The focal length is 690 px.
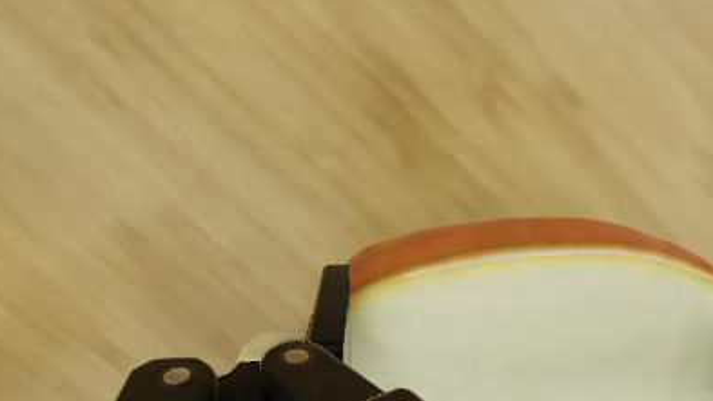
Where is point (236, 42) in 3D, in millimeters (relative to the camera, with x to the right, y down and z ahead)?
(-34, -45, 203)

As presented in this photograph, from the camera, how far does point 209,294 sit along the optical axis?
0.230m

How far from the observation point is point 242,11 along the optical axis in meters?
0.200

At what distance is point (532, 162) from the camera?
8.18 inches

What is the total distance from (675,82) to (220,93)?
13.2 centimetres

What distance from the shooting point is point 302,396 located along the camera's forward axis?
0.102 metres

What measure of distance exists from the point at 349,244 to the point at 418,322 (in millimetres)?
83

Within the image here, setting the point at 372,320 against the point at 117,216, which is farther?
the point at 117,216

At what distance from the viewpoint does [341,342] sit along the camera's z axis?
0.121 meters

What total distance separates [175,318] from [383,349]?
4.49 inches

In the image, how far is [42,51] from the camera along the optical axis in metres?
0.208

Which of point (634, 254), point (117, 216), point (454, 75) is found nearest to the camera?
point (634, 254)

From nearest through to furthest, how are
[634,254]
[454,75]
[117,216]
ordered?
[634,254]
[454,75]
[117,216]

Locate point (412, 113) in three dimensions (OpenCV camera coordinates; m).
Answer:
(0.017, -0.026, 0.206)

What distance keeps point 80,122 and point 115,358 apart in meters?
0.083

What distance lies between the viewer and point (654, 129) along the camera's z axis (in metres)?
0.202

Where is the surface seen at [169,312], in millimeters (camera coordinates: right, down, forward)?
(-63, 38, 233)

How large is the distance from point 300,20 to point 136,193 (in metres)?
0.075

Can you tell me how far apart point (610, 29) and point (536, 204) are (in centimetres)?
5.4

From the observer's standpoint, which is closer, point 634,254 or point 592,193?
point 634,254

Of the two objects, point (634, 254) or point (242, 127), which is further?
point (242, 127)

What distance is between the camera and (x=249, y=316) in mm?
231

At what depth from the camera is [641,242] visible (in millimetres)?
139
